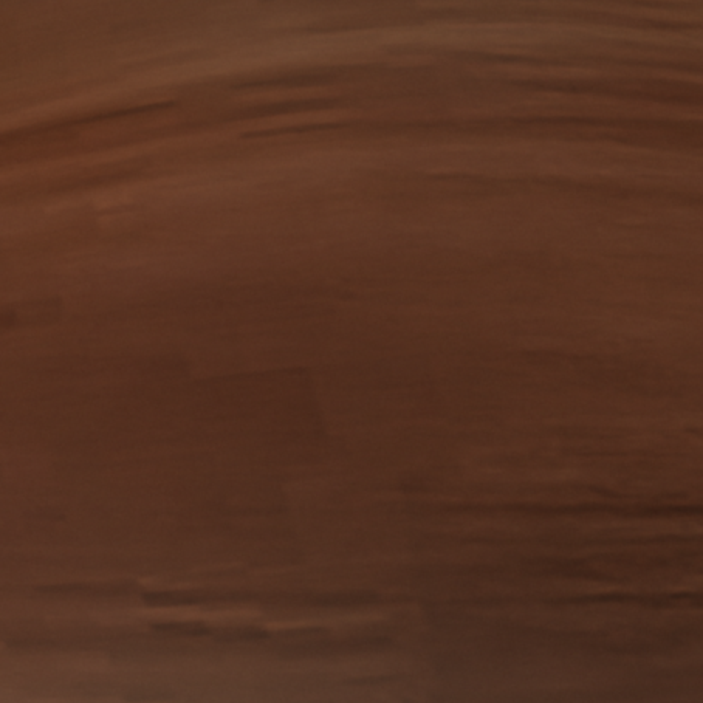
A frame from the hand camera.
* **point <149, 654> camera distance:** 91 mm.
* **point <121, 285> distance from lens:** 103 mm.
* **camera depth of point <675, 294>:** 97 mm.
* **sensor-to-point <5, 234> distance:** 107 mm.
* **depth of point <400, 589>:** 91 mm.
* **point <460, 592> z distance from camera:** 90 mm.
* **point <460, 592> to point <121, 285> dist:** 61 mm.
